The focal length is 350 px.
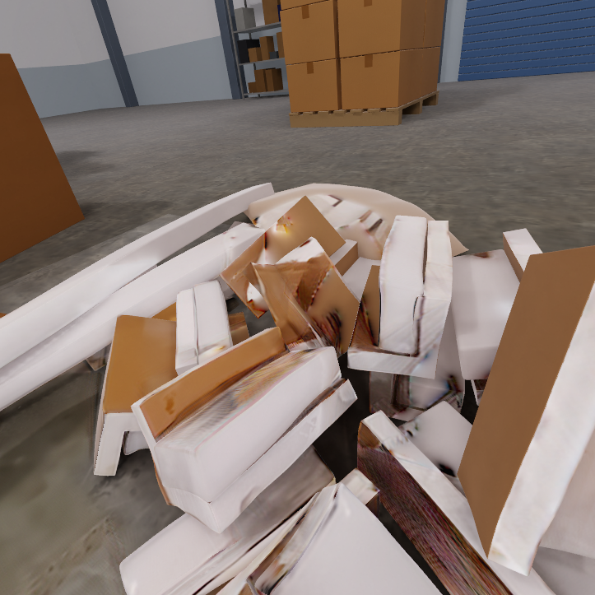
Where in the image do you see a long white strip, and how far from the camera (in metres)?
[104,279], 0.711 metres

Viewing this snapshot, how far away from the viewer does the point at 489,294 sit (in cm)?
44.5

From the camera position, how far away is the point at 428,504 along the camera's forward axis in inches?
13.09

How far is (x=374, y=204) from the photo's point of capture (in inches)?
30.53

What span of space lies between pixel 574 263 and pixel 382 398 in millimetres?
323

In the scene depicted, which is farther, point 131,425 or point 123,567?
point 131,425

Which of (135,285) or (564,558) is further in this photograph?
(135,285)

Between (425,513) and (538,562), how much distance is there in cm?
9.4

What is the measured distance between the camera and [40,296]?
2.204ft

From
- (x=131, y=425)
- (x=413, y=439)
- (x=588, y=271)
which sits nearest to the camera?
(x=588, y=271)

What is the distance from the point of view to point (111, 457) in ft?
1.592

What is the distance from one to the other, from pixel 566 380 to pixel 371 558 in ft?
0.572

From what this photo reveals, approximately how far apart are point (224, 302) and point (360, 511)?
0.448 meters

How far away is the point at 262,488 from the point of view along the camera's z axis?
35.9cm

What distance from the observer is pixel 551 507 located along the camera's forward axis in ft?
0.778

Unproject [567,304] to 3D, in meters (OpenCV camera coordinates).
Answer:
(0.189, 0.005, 0.245)

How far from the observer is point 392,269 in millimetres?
415

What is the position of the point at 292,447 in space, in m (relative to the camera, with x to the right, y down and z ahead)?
(-0.005, 0.165, 0.391)
